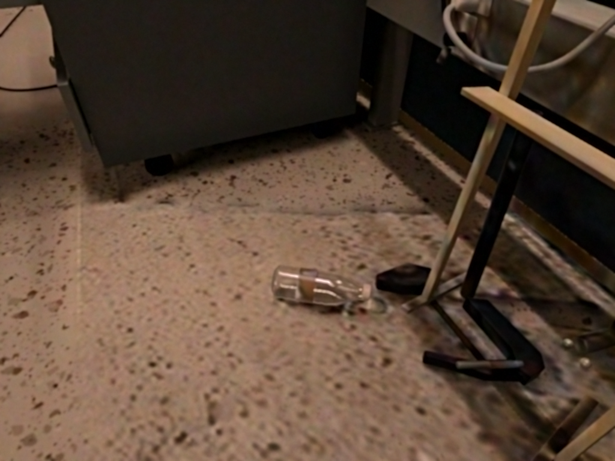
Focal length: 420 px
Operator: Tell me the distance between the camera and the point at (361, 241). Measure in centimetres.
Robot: 85.3 centimetres
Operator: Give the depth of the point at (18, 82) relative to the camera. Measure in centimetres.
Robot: 132.8 centimetres
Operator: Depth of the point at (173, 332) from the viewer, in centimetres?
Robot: 69.2 centimetres
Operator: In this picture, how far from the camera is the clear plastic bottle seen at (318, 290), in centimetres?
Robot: 70.4 centimetres
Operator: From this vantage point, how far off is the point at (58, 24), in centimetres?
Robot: 68.1 centimetres
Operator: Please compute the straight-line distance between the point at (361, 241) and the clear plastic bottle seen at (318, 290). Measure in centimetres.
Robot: 19.1 centimetres
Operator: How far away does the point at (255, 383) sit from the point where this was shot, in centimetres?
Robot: 63.2 centimetres
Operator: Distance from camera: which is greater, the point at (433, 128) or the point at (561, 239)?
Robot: The point at (433, 128)
